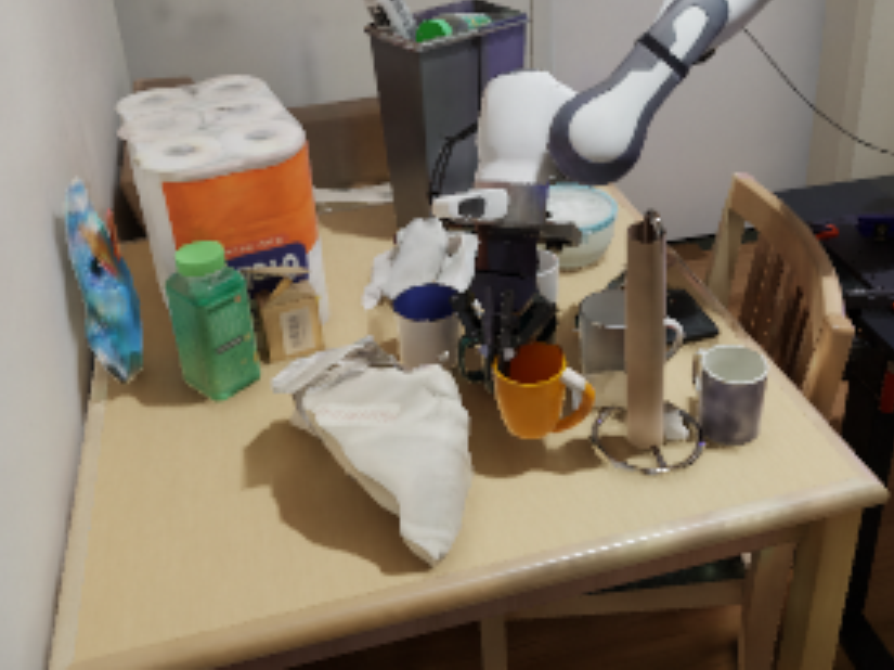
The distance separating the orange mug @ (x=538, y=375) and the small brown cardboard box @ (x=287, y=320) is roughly 0.4 meters.
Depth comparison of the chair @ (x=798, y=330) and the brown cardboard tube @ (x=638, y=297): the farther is the chair.
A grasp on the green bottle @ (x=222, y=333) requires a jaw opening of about 0.1 meters.
